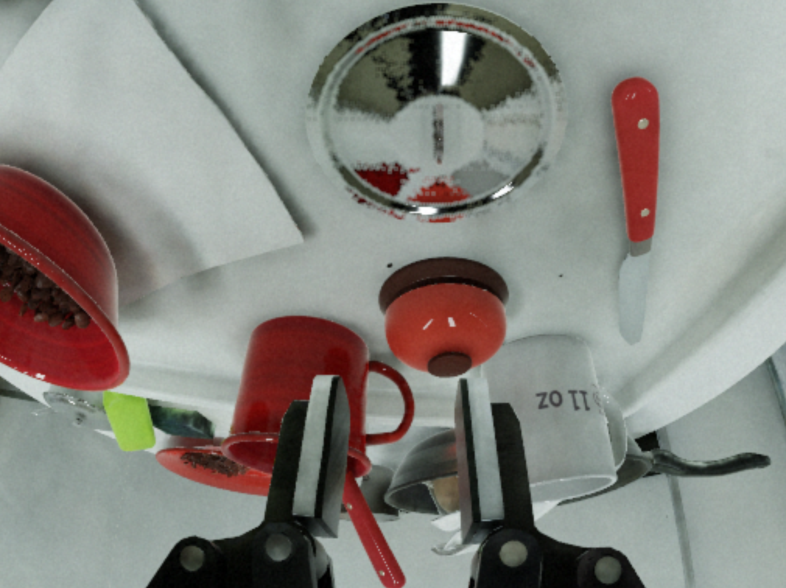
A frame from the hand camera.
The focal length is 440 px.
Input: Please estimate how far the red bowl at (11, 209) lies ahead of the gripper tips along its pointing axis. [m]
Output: 0.049 metres
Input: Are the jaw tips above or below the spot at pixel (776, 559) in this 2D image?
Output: above
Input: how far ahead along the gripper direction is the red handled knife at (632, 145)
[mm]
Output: 85 millimetres
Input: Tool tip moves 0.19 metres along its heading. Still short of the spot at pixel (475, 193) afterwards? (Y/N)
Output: N
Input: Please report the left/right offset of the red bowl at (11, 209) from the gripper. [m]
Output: 0.161 metres to the left
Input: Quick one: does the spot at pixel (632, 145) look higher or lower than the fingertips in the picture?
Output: higher
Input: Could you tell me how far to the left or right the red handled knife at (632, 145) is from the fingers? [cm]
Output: 8.6 centimetres to the right
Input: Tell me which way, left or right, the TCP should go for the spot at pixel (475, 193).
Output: right
